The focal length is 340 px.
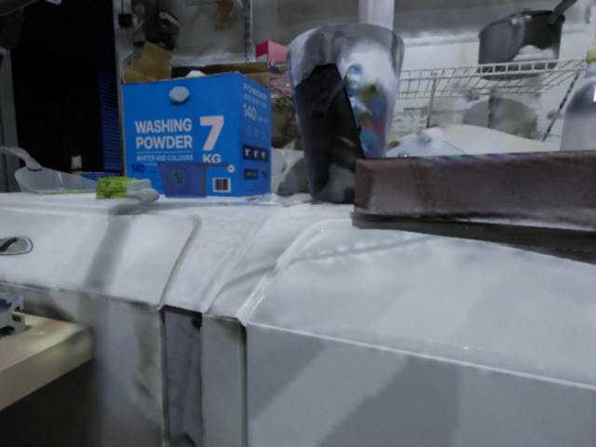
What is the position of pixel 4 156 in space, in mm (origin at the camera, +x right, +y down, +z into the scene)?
(-1490, -338, 1735)

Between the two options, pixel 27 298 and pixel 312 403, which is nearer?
pixel 312 403

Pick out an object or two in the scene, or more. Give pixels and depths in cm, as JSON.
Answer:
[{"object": "blue scoop", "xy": [179, 185], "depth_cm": 61.8}, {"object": "wooden cutlery tray", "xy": [480, 195], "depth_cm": 31.4}, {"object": "grey saucepan", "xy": [497, 38], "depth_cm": 78.9}, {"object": "dustpan", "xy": [72, 185], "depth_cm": 86.5}, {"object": "green brush", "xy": [145, 192], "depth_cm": 48.5}, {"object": "trash can", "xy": [370, 59], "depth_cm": 48.4}]

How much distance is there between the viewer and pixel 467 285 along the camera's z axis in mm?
290

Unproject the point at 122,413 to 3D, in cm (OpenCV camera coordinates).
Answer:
(-20.1, 21.8, 39.2)

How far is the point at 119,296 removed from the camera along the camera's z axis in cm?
37.6

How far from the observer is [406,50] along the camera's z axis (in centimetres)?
112.3

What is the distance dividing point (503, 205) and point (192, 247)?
1.088ft

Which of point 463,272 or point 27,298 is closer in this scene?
point 463,272

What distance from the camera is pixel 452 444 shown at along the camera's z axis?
25.7cm

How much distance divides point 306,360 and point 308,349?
11 millimetres

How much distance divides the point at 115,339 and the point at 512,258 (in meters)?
0.41

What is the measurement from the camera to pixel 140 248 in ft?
1.40

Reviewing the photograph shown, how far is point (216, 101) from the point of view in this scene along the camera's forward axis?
0.68 metres

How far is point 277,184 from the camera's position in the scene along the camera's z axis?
35.70 inches

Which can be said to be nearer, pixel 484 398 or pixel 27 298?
pixel 484 398

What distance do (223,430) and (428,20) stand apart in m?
1.24

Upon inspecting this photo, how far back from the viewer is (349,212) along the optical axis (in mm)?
421
